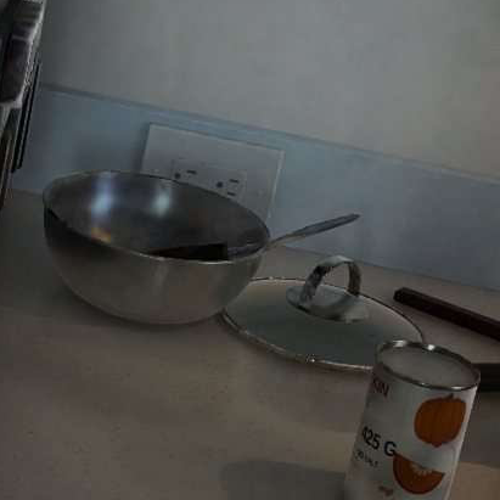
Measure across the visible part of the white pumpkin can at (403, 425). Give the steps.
True span ≈ 7.3 cm
Edges: (361, 415), (463, 440)
Span in the image = √((463 − 361)² + (440 − 415)²) = 105 px
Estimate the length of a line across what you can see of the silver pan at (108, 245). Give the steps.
True span ≈ 17.6 cm
Edges: (44, 227), (256, 270)
Span in the image = √((256 − 44)² + (270 − 227)²) = 216 px
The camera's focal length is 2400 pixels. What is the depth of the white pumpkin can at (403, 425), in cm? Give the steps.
Distance from the camera = focal length × true span / span in the image = 2400 × 7.3 / 105 = 166.9 cm
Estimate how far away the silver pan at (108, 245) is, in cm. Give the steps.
Distance from the camera = focal length × true span / span in the image = 2400 × 17.6 / 216 = 195.6 cm
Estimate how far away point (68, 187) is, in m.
2.047
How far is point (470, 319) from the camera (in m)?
2.072
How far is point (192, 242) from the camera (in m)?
2.076
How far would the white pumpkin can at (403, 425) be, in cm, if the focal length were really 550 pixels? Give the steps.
Distance from the camera = focal length × true span / span in the image = 550 × 7.3 / 105 = 38.2 cm
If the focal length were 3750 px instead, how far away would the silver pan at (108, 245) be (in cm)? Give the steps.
Distance from the camera = focal length × true span / span in the image = 3750 × 17.6 / 216 = 305.6 cm
